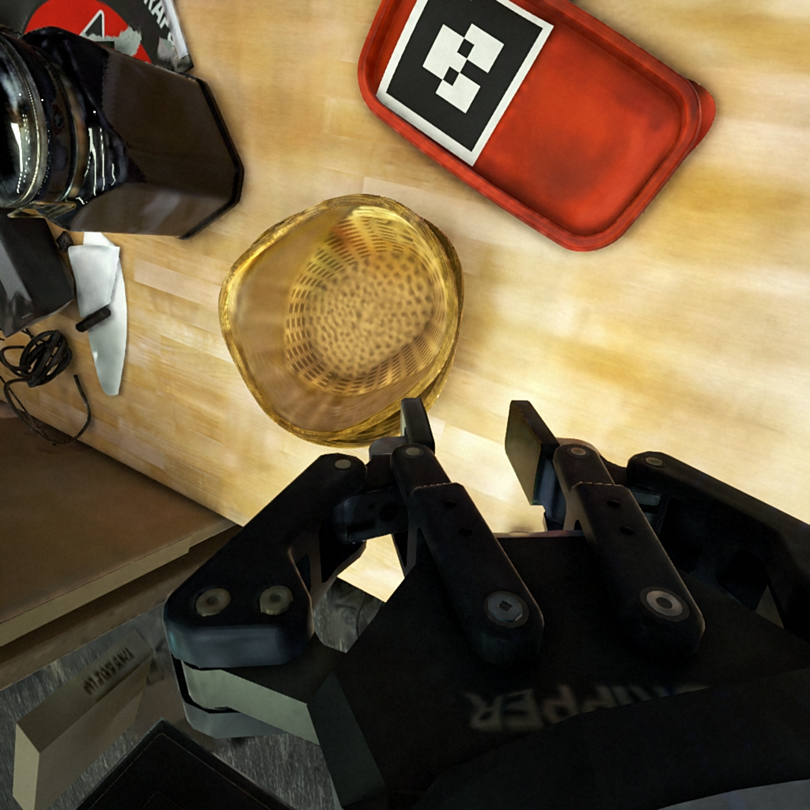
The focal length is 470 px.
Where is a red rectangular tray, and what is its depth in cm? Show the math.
Pixel: (615, 123)
Edge pixels: (380, 4), (663, 187)
Size in the image = sqrt((663 - 380)^2 + (187 - 4)^2) = 337 px
Real size: about 24.2 cm
Depth = focal length * real size / size in the image = 470 * 24.2 / 337 = 33.8 cm
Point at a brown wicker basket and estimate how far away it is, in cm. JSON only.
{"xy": [327, 285], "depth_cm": 41.3}
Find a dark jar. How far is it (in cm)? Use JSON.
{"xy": [110, 119], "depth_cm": 32.7}
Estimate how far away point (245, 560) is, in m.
0.086
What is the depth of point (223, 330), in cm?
39.3
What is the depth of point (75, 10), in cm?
45.5
